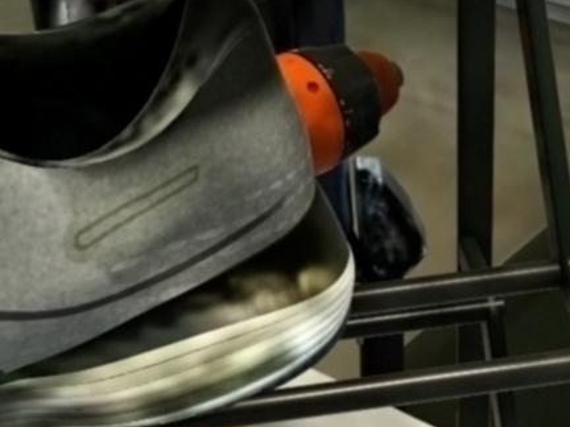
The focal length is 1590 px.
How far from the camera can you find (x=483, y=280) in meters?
0.51

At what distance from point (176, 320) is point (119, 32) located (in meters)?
0.09

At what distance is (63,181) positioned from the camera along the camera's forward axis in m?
0.42

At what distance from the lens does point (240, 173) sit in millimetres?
444

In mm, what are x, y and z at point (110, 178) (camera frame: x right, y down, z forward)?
(-47, -9, 426)

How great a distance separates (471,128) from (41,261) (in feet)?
0.81

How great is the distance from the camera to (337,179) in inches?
35.46

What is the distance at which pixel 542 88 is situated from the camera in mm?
504

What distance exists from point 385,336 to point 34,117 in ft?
1.77

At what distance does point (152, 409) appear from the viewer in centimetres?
45.1

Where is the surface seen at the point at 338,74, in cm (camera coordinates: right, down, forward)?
(2.1, -5.4, 61.9)

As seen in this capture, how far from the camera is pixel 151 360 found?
448 mm

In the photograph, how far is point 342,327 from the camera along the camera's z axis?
484 millimetres

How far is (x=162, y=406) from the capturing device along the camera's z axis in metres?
0.45

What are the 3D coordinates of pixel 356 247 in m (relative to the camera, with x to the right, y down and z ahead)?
(0.042, 0.019, 0.939)

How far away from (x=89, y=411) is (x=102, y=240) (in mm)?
53

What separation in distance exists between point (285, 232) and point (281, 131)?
0.03 m
